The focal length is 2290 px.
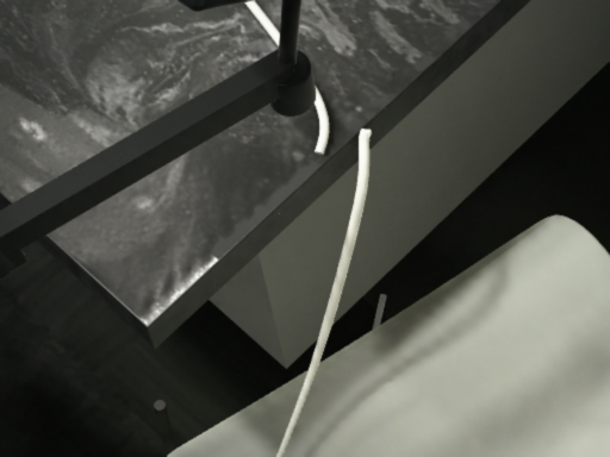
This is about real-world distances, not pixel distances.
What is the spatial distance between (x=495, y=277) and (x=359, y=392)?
0.16 metres

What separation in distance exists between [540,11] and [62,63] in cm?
97.0

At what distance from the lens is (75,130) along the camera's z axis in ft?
5.98

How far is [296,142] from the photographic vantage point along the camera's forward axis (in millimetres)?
1798

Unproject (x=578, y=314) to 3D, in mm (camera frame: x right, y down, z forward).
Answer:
(243, 77, 2033)

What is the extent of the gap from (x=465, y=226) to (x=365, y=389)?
86.1 centimetres

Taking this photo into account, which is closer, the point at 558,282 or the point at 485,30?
the point at 485,30

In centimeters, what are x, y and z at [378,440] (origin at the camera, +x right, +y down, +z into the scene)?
(6.4, 18.6, 200.3)

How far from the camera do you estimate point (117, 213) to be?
1.78 meters

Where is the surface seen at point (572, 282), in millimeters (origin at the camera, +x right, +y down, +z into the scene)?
(239, 48, 2043)

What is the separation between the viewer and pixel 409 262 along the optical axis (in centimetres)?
284.2

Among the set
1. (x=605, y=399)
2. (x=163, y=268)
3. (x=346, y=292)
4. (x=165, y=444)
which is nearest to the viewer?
(x=163, y=268)

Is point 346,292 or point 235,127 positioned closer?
point 235,127

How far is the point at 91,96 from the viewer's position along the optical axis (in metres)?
1.84

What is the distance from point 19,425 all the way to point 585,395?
978 mm

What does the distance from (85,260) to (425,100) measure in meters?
0.91

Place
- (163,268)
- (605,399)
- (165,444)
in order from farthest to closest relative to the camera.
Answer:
(165,444) > (605,399) > (163,268)

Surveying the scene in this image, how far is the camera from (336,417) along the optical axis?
2.01 m

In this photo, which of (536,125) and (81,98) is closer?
(81,98)

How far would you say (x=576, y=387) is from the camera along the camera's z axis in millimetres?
2017

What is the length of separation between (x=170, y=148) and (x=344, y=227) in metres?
1.21

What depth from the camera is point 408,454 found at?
2000 mm

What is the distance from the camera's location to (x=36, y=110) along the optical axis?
1837 mm
